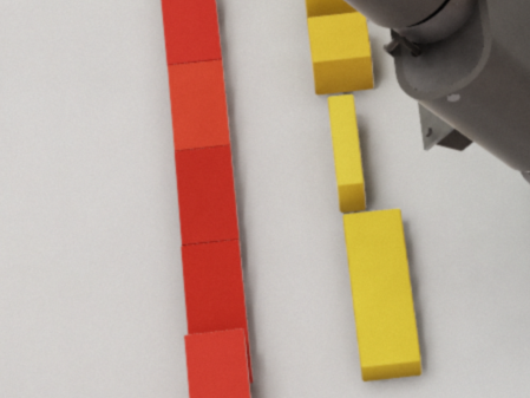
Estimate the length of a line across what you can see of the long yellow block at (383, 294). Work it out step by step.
True span ≈ 2.8 cm
Edge pixels: (351, 298), (411, 291)
Span in pixels = √((411 − 351)² + (298 − 291)²) = 60 px
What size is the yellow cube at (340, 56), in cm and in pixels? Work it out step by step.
True span ≈ 3.9 cm
Edge pixels: (336, 14), (345, 92)
Span in pixels = √((345 − 336)² + (92 − 14)²) = 79 px
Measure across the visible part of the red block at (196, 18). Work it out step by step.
True span ≈ 2.8 cm
Edge pixels: (163, 22), (218, 16)
Span in pixels = √((218 − 163)² + (22 − 16)²) = 55 px
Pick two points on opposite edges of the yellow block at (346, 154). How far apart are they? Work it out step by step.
True span ≈ 5.9 cm
Edge pixels: (340, 95), (353, 211)
Span in pixels = √((353 − 340)² + (211 − 95)²) = 117 px
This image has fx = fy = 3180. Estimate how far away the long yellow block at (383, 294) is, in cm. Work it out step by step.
Depth = focal length × true span / span in pixels = 3180 × 2.8 / 60 = 148.4 cm
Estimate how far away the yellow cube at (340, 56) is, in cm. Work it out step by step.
Depth = focal length × true span / span in pixels = 3180 × 3.9 / 79 = 157.0 cm
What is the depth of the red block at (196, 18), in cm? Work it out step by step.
Depth = focal length × true span / span in pixels = 3180 × 2.8 / 55 = 161.9 cm
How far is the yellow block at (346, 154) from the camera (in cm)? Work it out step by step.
Depth = focal length × true span / span in pixels = 3180 × 5.9 / 117 = 160.4 cm
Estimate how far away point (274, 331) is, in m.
1.486
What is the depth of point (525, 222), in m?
1.520
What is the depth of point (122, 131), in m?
1.562
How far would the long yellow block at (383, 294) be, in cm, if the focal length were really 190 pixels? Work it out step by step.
Depth = focal length × true span / span in pixels = 190 × 2.8 / 60 = 8.9 cm
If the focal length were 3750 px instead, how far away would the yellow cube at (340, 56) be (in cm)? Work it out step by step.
Depth = focal length × true span / span in pixels = 3750 × 3.9 / 79 = 185.1 cm
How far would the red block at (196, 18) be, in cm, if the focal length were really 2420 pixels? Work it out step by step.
Depth = focal length × true span / span in pixels = 2420 × 2.8 / 55 = 123.2 cm
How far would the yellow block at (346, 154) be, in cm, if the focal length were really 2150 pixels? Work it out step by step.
Depth = focal length × true span / span in pixels = 2150 × 5.9 / 117 = 108.4 cm
